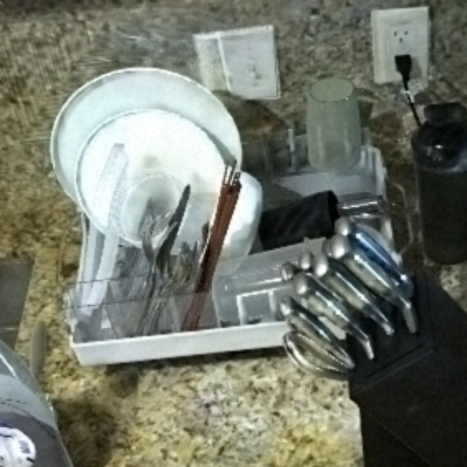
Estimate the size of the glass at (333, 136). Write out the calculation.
Physical size ≈ 13.0 cm
Edges: (333, 78), (333, 171)
Size in the image = 171 - 78 = 93 px
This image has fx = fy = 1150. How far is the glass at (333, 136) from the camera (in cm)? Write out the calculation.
Depth = focal length · physical size / size in the image = 1150 · 13.0 / 93 = 160.8 cm
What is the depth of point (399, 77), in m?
1.643
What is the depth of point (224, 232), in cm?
132.3
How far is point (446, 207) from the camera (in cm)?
150.0
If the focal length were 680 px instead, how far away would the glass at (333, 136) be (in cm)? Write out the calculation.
Depth = focal length · physical size / size in the image = 680 · 13.0 / 93 = 95.1 cm
